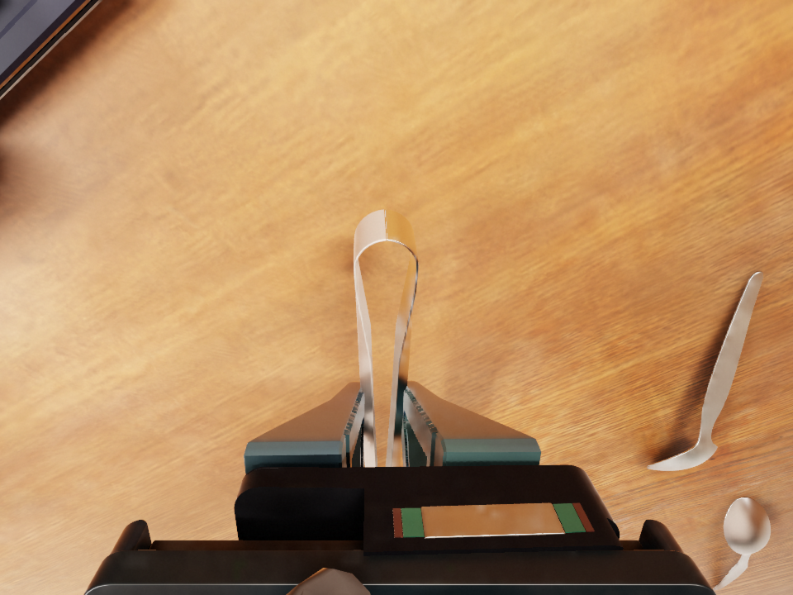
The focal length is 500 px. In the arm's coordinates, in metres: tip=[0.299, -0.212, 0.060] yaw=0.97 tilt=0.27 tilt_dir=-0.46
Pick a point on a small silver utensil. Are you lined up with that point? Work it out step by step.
Small silver utensil: at (690, 458)
Going straight down, the gripper lands at: (377, 334)
Offset right in the picture: about 0.150 m
Offset up in the picture: about -0.069 m
Picture right, in the arm's axes = (cos(yaw), sin(yaw)) = (cos(0.97), sin(0.97)) = (0.565, 0.825)
Picture up, in the arm's axes = (-sin(yaw), cos(yaw)) = (-0.825, 0.565)
Move = offset right * picture right + offset up * picture up = 0.150 * (0.565, 0.825) + (-0.069) * (-0.825, 0.565) = (0.142, 0.085) m
Goal = tip + move = (0.299, -0.212) + (0.142, 0.085) = (0.441, -0.127) m
Length of the move = sqrt(0.142^2 + 0.085^2) = 0.165 m
Lined up (within 0.02 m)? 0.165 >= 0.02, so no
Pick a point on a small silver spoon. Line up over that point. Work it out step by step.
Small silver spoon: at (747, 534)
Going straight down, the gripper lands at: (377, 334)
Offset right in the picture: about 0.224 m
Offset up in the picture: about -0.157 m
Picture right, in the arm's axes = (cos(yaw), sin(yaw)) = (cos(0.97), sin(0.97)) = (0.565, 0.825)
Picture up, in the arm's axes = (-sin(yaw), cos(yaw)) = (-0.825, 0.565)
Move = offset right * picture right + offset up * picture up = 0.224 * (0.565, 0.825) + (-0.157) * (-0.825, 0.565) = (0.256, 0.096) m
Goal = tip + move = (0.299, -0.212) + (0.256, 0.096) = (0.555, -0.116) m
Length of the move = sqrt(0.256^2 + 0.096^2) = 0.273 m
Lined up to begin with (within 0.02 m)? 0.273 >= 0.02, so no
